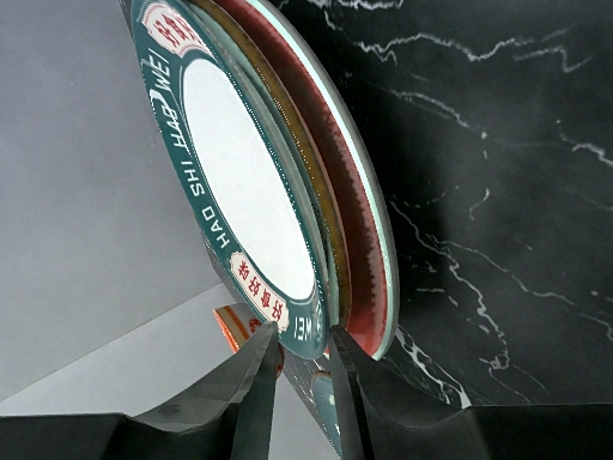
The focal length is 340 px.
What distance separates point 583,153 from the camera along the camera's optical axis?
79mm

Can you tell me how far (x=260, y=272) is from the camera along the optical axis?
248 mm

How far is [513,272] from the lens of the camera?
109 mm

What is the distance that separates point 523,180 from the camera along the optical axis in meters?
0.093

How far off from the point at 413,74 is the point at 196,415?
0.356ft

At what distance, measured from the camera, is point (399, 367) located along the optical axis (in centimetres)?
20.3

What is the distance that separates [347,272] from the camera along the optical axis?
12.7cm

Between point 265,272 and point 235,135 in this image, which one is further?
point 265,272

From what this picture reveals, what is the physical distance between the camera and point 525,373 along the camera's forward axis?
12.3cm

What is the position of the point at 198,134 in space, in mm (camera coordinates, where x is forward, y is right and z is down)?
(233, -74, -65)

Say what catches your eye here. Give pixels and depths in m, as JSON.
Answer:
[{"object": "plate", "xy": [243, 211], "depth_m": 0.239}]

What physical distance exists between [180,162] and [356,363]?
0.221 meters

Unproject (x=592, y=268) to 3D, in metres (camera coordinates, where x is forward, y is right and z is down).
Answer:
(0.088, 0.074, 0.010)

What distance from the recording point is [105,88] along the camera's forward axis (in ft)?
1.452

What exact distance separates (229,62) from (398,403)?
0.102m

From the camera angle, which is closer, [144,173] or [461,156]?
[461,156]

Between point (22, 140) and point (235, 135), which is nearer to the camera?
point (235, 135)

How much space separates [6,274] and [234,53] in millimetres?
549
